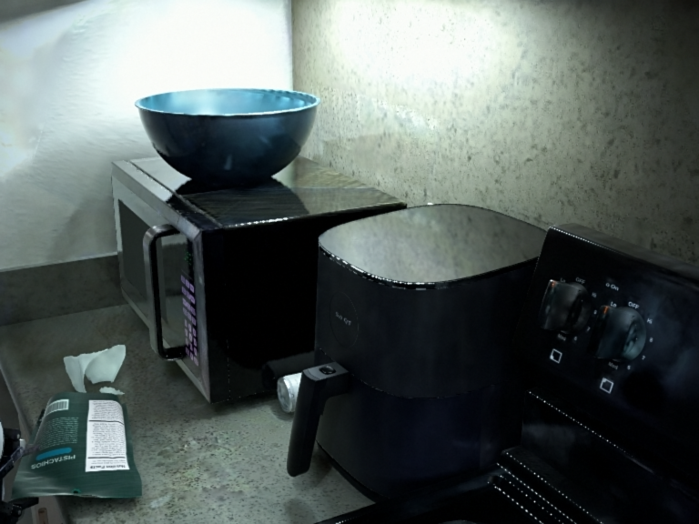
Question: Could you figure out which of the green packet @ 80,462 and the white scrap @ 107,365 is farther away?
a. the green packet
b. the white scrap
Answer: b.

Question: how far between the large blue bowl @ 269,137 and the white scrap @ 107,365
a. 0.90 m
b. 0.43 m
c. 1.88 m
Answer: b.

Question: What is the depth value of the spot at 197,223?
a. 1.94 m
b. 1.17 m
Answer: b.

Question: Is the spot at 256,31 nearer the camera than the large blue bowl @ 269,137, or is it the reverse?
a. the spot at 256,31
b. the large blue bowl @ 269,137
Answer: b.

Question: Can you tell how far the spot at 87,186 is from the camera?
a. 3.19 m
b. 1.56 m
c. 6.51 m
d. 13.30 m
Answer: b.

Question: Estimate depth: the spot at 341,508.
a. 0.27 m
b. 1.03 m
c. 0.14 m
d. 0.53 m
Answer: b.

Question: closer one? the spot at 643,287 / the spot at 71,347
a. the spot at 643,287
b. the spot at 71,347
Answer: a.

